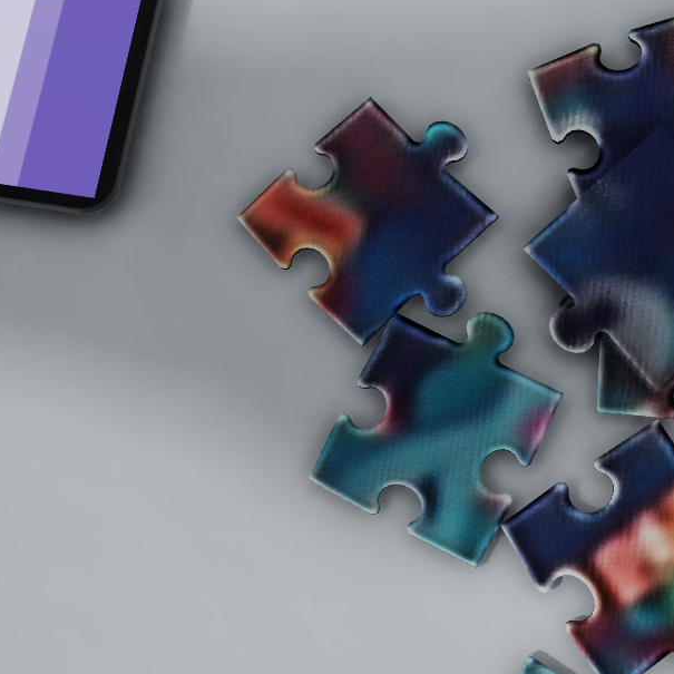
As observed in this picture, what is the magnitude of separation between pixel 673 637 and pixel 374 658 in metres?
0.07

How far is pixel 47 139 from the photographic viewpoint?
0.34m

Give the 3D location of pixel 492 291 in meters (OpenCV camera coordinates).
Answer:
(0.038, -0.011, 0.337)

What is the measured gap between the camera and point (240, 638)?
32.3cm

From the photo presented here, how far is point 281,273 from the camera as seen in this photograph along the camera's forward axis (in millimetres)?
341

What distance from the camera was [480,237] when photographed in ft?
1.11

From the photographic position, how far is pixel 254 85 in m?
0.35

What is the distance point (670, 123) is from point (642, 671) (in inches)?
5.06

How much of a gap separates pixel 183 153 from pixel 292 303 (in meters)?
0.05

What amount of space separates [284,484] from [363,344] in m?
0.04

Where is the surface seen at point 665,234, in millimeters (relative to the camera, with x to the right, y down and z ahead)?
(78, -24, 329)

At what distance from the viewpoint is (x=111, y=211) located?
1.138 ft

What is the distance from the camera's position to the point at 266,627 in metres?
0.32

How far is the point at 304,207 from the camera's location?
0.34m

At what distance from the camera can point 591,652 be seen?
31.6 cm

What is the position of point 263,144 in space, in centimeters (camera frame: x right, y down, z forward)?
(-1.9, -4.9, 34.8)

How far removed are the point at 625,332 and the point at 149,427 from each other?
0.377ft
